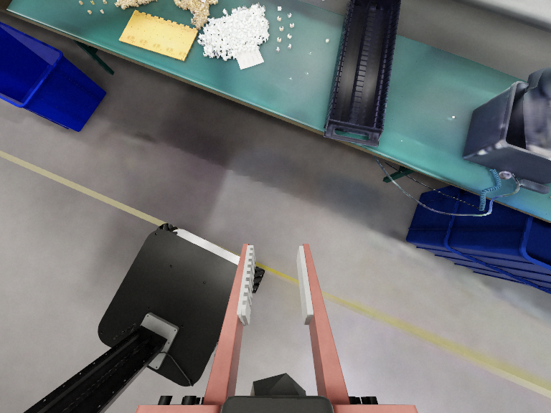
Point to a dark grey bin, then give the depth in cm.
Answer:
(494, 153), 38.6 cm

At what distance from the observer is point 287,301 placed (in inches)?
43.65

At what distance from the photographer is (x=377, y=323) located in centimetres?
109.1

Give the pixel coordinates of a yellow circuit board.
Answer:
(164, 35)

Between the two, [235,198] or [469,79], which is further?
[235,198]

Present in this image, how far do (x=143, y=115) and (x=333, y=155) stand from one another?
148.8 centimetres

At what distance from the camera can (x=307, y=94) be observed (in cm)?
46.2

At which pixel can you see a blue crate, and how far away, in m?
[53,92], 1.057 m

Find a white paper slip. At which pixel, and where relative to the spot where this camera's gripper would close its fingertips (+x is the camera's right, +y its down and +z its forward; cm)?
(243, 59), offset (-9.1, -45.3, 35.7)

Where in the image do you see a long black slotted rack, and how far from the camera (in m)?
(368, 78), 0.464 m

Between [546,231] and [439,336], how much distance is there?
83.1 centimetres

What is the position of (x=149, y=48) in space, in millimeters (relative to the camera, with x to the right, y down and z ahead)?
(-359, -452, 475)

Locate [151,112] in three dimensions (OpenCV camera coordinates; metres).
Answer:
(-0.953, -0.721, 1.282)

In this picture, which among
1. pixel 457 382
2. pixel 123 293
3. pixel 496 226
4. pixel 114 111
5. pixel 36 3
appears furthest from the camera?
pixel 114 111

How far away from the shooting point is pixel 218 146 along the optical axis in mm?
1247

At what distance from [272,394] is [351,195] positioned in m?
1.289

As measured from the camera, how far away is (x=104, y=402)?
18.93 inches

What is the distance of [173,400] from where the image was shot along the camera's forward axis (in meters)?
1.037

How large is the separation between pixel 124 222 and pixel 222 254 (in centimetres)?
78.4

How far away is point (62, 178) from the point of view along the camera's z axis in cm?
121.7

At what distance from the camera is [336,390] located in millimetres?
61

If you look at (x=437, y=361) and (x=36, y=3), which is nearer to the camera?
(x=36, y=3)
